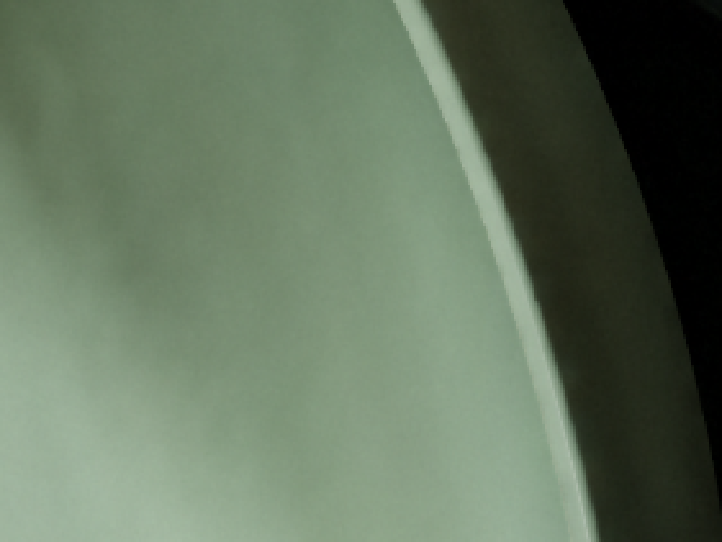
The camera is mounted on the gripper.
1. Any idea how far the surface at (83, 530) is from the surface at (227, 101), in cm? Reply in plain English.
Measured point to point, the surface at (83, 530) and the surface at (227, 101) are 5.1 centimetres apart.
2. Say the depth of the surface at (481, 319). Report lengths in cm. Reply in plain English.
Measured from the camera, the surface at (481, 319) is 15.1 centimetres away.
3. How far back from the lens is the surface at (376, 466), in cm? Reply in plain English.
The range from the camera to the surface at (376, 466) is 16.4 centimetres.
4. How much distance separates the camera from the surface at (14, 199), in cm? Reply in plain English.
The camera is separated from the surface at (14, 199) by 19.6 centimetres.
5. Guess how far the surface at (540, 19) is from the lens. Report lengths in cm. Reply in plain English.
From where the picture was taken, the surface at (540, 19) is about 13.1 centimetres away.
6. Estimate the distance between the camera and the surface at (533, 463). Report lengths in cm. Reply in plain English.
The surface at (533, 463) sits 15.1 centimetres from the camera.
